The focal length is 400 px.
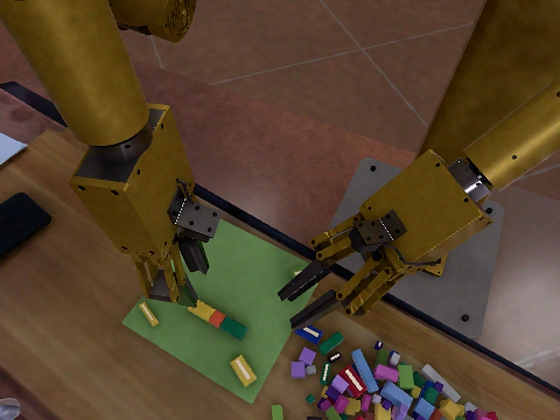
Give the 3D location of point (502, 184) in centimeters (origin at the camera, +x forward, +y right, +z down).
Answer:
(35.0, 19.6, -2.2)

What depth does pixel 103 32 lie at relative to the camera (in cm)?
20.4

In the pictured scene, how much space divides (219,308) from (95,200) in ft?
0.947

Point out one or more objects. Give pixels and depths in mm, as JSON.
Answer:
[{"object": "yellow brick", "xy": [249, 377], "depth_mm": 463}, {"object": "white brick", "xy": [450, 394], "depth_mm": 462}, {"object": "red brick", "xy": [355, 379], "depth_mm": 457}]

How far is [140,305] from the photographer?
0.510 metres

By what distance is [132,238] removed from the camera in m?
0.308

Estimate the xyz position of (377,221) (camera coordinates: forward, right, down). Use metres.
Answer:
(0.399, 0.097, 0.011)

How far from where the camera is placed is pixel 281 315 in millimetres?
518

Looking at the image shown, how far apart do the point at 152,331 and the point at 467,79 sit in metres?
0.591

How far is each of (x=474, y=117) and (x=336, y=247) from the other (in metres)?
0.404

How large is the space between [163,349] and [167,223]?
0.236m

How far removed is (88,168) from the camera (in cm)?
26.6

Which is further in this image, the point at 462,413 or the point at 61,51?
the point at 462,413

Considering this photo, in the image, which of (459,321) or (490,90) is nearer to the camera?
(490,90)

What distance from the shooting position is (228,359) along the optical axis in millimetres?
486

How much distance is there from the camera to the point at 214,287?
1.766 ft

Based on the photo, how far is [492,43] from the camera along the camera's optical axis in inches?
22.41

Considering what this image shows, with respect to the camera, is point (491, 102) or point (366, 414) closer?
point (366, 414)
